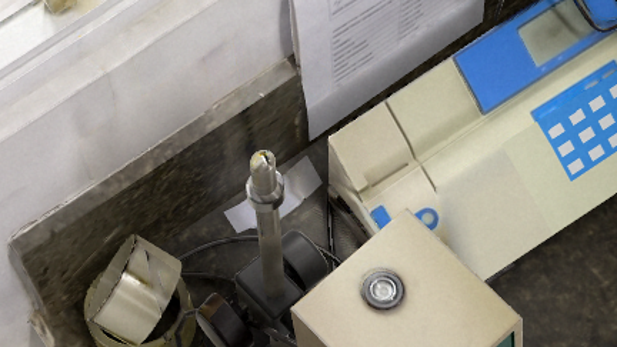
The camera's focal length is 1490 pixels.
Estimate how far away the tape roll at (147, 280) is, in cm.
129.0
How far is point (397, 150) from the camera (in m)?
1.299
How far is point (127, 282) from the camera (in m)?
1.262
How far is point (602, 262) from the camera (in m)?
1.343
